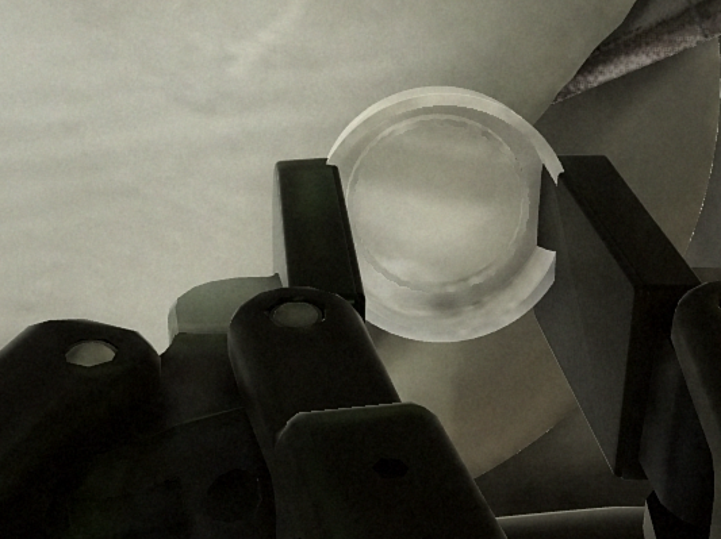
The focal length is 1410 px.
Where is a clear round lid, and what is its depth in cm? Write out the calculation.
Position in the image: (432, 197)
Opposite edges: (424, 86), (487, 333)
Span in pixels = sqrt((487 - 424)**2 + (333 - 86)**2) = 255 px
Physical span ~ 3.0 cm
Depth = focal length * physical span / span in pixels = 1410 * 3.0 / 255 = 16.6 cm
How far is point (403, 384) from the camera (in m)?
0.274
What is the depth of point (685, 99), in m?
0.247
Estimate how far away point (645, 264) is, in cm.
13.9
